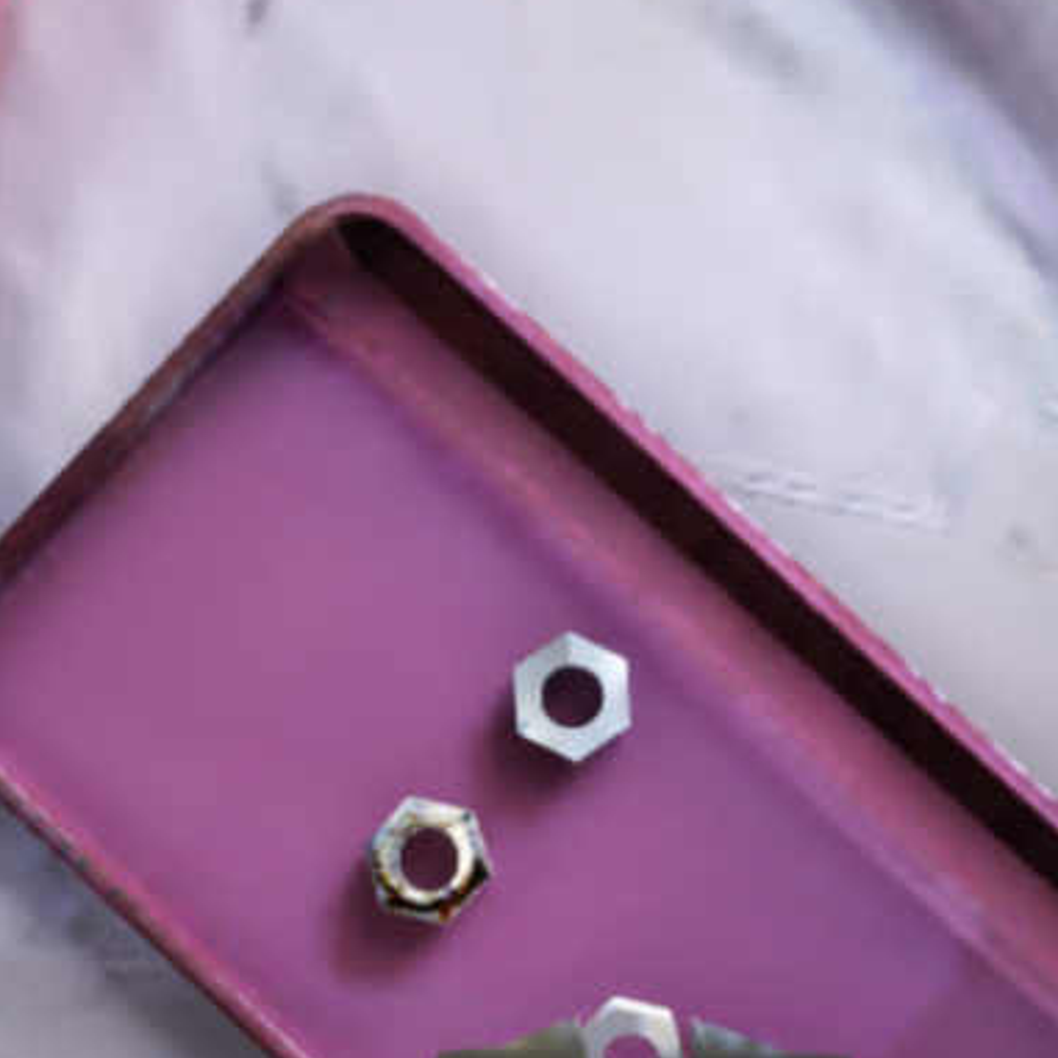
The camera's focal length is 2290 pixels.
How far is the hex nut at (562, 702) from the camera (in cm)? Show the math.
Actual span ≈ 1.4 cm
Edges: (519, 731), (624, 662)
Span in the image = √((624 − 519)² + (731 − 662)²) = 126 px
Depth = focal length × actual span / span in the image = 2290 × 1.4 / 126 = 25.4 cm
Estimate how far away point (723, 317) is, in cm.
28.1
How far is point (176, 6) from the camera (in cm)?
28.8
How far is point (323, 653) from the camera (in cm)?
27.1
